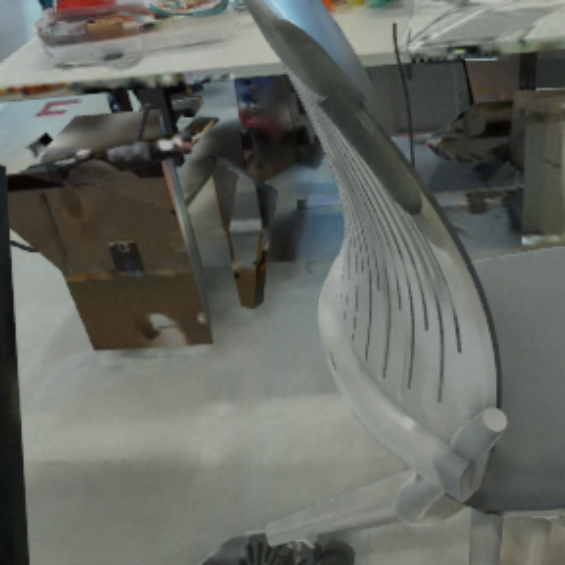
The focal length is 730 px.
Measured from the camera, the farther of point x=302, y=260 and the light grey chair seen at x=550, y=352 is point x=302, y=260.
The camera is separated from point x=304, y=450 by 1.35 m.
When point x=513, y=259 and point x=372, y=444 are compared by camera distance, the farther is point x=372, y=444.
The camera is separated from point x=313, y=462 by 1.33 m.
